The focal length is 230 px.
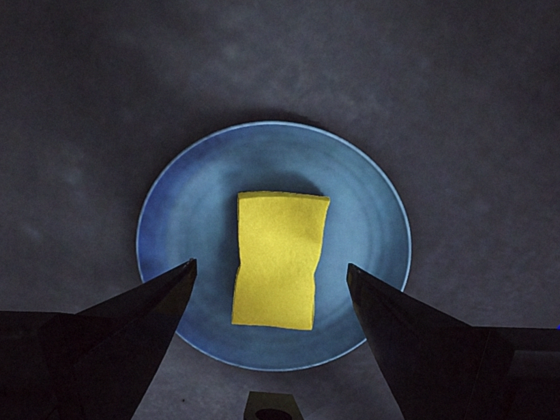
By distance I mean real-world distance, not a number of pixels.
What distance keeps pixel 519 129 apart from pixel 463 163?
41 mm

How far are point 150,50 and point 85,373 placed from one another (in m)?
0.18

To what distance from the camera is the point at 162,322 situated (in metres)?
0.09

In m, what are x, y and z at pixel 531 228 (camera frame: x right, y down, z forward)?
(0.196, 0.013, 0.197)

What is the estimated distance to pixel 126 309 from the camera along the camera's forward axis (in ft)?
0.25

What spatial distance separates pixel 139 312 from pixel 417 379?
0.311ft

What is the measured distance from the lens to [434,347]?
0.242 ft

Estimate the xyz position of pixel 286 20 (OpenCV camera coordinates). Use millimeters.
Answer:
(4, -125, 145)

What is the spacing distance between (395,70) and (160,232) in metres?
0.20

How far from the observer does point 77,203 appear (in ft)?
0.58

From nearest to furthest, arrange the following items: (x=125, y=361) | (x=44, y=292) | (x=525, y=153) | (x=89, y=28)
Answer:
(x=125, y=361), (x=89, y=28), (x=525, y=153), (x=44, y=292)

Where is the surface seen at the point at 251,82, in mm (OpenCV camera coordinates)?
(-21, -90, 156)

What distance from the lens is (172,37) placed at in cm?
14.5

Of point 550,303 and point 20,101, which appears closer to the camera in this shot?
point 20,101

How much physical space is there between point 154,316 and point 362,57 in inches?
7.39

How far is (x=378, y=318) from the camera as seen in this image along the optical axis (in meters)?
0.10

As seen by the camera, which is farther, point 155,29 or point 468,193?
point 468,193

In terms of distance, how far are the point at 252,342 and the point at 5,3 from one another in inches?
12.05

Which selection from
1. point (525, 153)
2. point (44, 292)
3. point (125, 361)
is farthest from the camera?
point (44, 292)

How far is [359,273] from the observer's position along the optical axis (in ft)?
0.39

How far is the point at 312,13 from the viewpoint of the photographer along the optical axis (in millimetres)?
144

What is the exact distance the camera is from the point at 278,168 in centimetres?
17.1

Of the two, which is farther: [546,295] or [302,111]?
[546,295]
